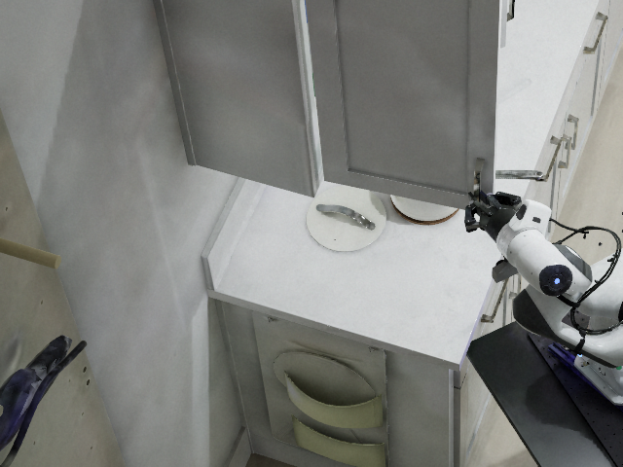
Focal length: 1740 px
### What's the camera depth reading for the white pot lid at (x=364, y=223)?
That's 4.37 m.

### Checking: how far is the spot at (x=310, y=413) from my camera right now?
4.59 m from the camera.

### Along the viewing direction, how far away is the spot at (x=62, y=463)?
The depth is 3.64 m.

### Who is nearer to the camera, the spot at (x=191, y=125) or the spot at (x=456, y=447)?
I'd say the spot at (x=191, y=125).

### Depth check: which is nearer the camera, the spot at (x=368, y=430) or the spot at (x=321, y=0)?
The spot at (x=321, y=0), by the look of it.

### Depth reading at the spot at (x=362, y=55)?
Around 3.43 m.

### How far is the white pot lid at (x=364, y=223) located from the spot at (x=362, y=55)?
Roughly 1.00 m in a straight line.

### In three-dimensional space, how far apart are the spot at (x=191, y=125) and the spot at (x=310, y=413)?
Estimated: 1.09 m.

